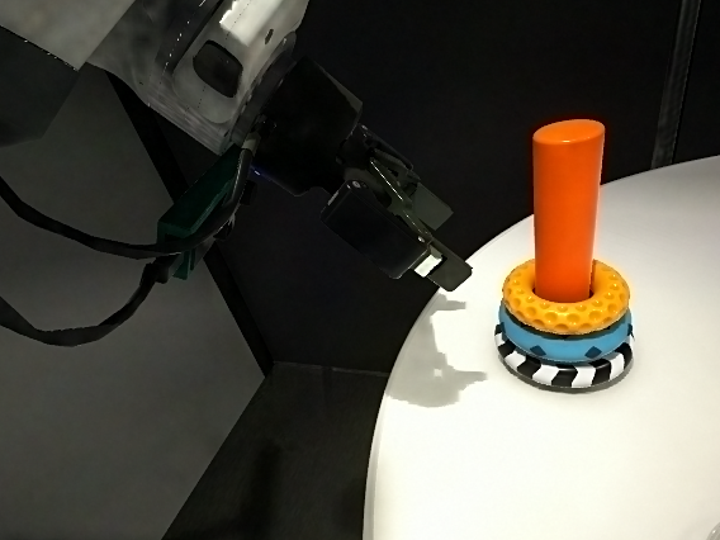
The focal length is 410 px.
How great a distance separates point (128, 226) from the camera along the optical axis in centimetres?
131.9

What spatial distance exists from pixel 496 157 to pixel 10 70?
44.51 inches

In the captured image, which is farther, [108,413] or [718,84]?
[108,413]

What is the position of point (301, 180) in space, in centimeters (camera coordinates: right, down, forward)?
(-3.7, -5.5, 25.3)

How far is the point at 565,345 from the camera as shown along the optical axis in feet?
1.002

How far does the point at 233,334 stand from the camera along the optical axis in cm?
177.5

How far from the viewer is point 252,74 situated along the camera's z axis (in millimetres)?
195

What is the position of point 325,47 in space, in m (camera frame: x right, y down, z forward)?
(-0.095, -0.593, 1.104)

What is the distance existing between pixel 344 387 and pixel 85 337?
1.718 m

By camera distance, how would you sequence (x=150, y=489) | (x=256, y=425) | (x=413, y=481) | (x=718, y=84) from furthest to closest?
(x=256, y=425)
(x=150, y=489)
(x=718, y=84)
(x=413, y=481)

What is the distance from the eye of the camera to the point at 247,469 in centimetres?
156.4

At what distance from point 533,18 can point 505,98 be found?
170mm

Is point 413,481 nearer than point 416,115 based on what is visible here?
Yes

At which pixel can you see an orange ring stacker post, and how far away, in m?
[576, 186], 0.264 m

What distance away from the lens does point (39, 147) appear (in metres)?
1.082

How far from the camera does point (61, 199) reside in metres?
1.129

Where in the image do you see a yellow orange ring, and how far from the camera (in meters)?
(610, 293), 0.302 meters

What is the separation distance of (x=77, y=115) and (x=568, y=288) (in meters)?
1.389

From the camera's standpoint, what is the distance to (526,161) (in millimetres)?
1105
